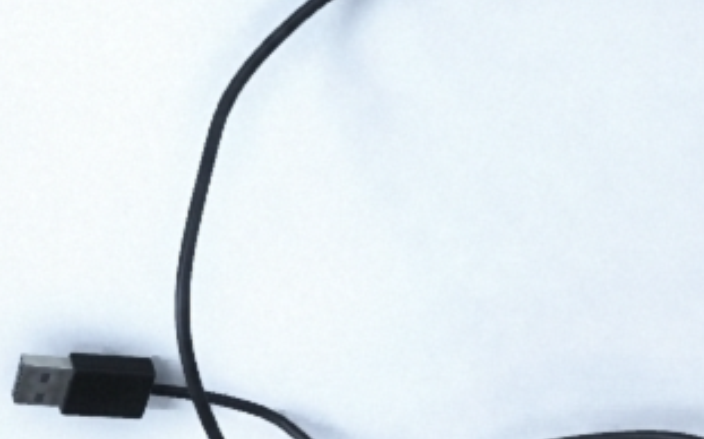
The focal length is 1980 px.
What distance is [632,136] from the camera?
0.435 m

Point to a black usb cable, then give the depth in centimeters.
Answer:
(48, 385), 46.8 centimeters

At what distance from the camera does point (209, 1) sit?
16.44 inches

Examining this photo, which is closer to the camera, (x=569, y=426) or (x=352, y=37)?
(x=352, y=37)

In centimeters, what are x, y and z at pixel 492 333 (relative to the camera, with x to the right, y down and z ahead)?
(3.3, 2.7, 47.1)

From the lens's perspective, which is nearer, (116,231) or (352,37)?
(352,37)

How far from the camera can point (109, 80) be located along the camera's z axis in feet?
1.413

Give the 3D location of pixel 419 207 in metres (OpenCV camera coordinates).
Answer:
(0.015, -0.003, 0.449)

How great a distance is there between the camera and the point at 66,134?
0.440 meters

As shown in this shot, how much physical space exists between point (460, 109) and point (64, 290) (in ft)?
0.348

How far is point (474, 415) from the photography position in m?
0.487

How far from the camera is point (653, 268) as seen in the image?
1.500 ft

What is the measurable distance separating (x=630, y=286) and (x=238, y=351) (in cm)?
9.5

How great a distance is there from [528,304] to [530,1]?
3.25 inches

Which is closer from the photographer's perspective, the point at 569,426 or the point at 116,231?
the point at 116,231

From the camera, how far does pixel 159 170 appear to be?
0.445m

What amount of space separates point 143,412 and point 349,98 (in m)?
0.100

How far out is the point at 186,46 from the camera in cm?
42.5
